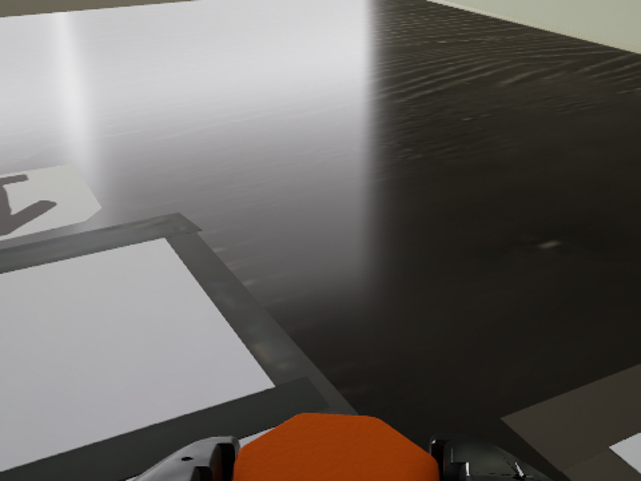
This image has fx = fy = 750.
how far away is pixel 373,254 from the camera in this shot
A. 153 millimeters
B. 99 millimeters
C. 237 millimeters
C. 237 millimeters
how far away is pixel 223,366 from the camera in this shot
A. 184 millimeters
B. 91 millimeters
A. 184 millimeters
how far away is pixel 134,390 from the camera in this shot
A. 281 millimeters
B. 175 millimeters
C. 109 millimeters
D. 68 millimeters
B. 175 millimeters
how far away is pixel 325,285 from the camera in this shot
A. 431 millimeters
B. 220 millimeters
B. 220 millimeters
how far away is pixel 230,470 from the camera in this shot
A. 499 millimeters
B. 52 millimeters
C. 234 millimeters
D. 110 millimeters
D. 110 millimeters
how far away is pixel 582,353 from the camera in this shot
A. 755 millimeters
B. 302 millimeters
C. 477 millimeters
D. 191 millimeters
D. 191 millimeters
